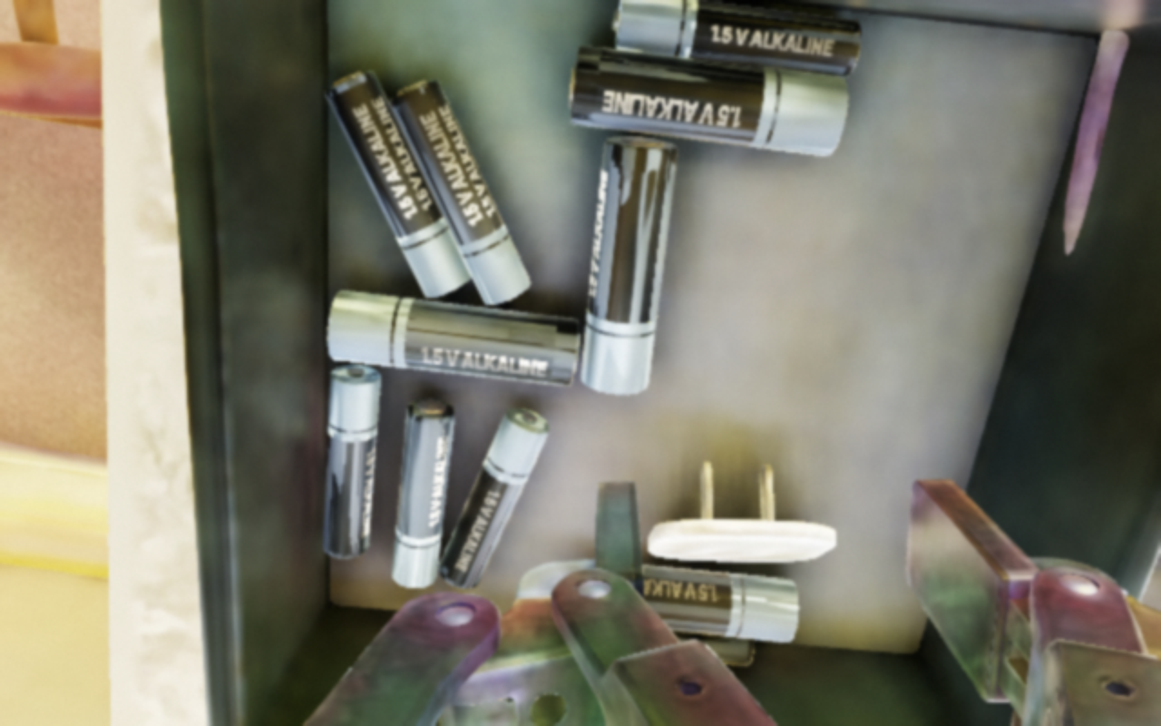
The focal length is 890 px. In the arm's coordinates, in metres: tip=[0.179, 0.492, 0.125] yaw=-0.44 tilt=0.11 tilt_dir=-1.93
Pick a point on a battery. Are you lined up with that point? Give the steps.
Battery: at (503, 282)
Going straight down, the gripper lands at: (740, 446)
Gap right in the image ≈ -0.050 m
Gap up in the image ≈ 0.041 m
Image right, in the arm's axes = (cos(yaw), sin(yaw)) = (cos(-0.44), sin(-0.44)) = (0.905, -0.426)
Image up, in the arm's axes = (-sin(yaw), cos(yaw)) = (0.426, 0.905)
Move = gap right · image right + gap up · image up = -0.050 · (0.905, -0.426) + 0.041 · (0.426, 0.905) = (-0.028, 0.058) m
Goal = tip + move = (0.179, 0.492) + (-0.028, 0.058) = (0.151, 0.550) m
Length of the move = √((-0.028)² + 0.058²) = 0.064 m
Lined up (within 0.02 m)? 0.064 ≥ 0.02, so no
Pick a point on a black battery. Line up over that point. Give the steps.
Black battery: at (619, 342)
Going straight down, the gripper lands at: (740, 446)
Gap right in the image ≈ -0.027 m
Gap up in the image ≈ 0.030 m
Image right, in the arm's axes = (cos(yaw), sin(yaw)) = (cos(-0.44), sin(-0.44)) = (0.905, -0.426)
Image up, in the arm's axes = (-sin(yaw), cos(yaw)) = (0.426, 0.905)
Move = gap right · image right + gap up · image up = -0.027 · (0.905, -0.426) + 0.030 · (0.426, 0.905) = (-0.012, 0.039) m
Goal = tip + move = (0.179, 0.492) + (-0.012, 0.039) = (0.167, 0.531) m
Length of the move = √((-0.012)² + 0.039²) = 0.041 m
Lined up before the move (within 0.02 m)? 0.041 ≥ 0.02, so no
